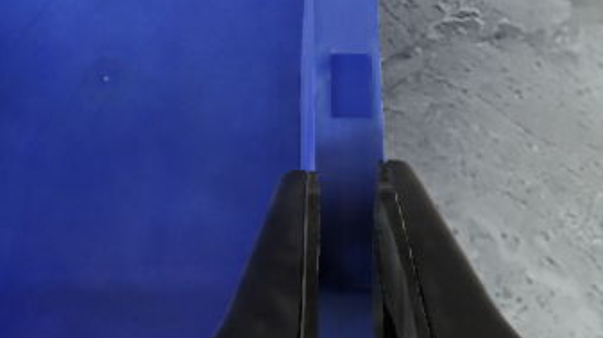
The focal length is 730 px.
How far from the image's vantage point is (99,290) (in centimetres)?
21.3

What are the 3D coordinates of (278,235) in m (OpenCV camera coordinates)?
(-0.003, 0.007, 0.083)

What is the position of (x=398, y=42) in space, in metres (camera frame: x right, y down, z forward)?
(0.032, -0.042, 0.238)

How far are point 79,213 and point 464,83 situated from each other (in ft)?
0.412

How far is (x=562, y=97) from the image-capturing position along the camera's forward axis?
0.231 m

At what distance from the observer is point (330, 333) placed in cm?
11.1

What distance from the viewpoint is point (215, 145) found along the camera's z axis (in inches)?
8.84

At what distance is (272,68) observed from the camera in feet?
0.758

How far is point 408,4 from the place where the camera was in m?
0.242

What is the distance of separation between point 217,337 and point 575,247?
175mm

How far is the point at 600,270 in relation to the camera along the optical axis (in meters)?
0.216

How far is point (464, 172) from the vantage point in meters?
0.225

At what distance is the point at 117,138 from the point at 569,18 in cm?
15.2

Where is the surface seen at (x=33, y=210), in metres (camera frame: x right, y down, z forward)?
(-0.080, 0.012, 0.220)

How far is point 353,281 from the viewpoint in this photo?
10.4 cm
